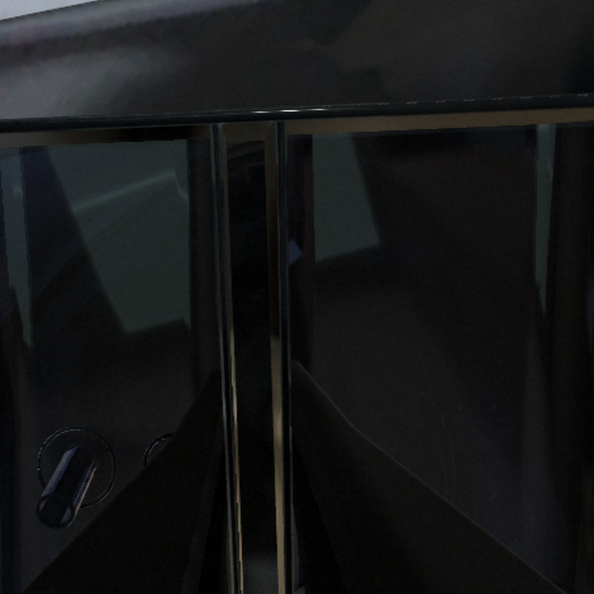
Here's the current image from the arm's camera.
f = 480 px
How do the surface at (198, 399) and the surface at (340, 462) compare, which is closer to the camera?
Comparing the surface at (198, 399) and the surface at (340, 462), the smaller distance from the camera belongs to the surface at (340, 462).
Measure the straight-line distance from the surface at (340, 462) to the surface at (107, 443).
The vector from the surface at (340, 462) to the surface at (107, 443) has a length of 92 millimeters.
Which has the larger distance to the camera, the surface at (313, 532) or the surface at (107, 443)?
Of the surface at (313, 532) and the surface at (107, 443), the camera is farther from the surface at (107, 443).
